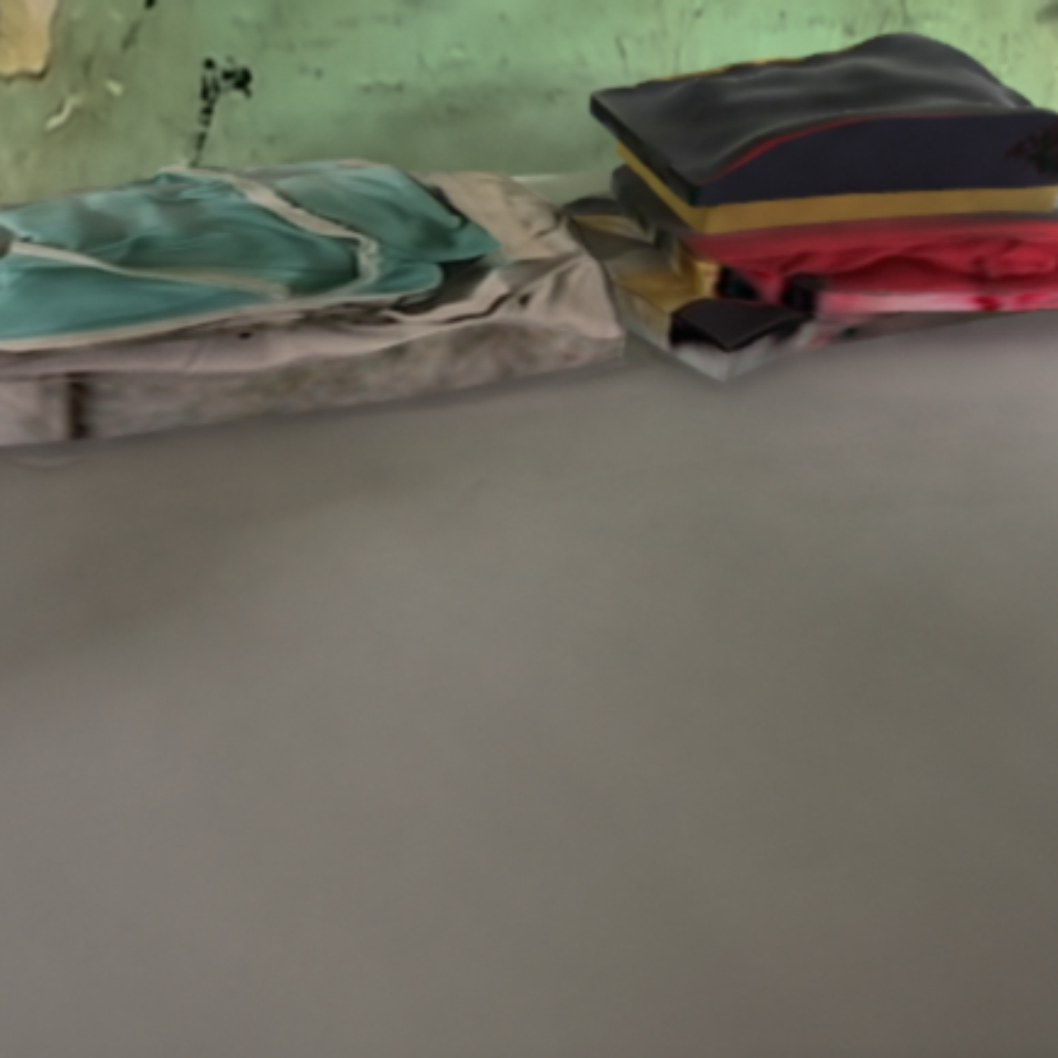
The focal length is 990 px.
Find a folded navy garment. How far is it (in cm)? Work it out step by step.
Location: (735, 111)
Opposite edges: (610, 130), (1035, 106)
Size in the image = √((1035 - 610)² + (130 - 106)²) = 426 px
True size ≈ 16.1 cm
Distance from the camera = focal length · true size / size in the image = 990 · 16.1 / 426 = 37.4 cm
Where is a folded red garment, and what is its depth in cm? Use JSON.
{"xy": [767, 268], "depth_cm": 31.4}
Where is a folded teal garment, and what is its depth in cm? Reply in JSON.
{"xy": [69, 265], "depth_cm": 30.6}
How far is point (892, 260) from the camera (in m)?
0.321
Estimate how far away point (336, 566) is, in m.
0.235
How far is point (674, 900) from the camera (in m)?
0.161
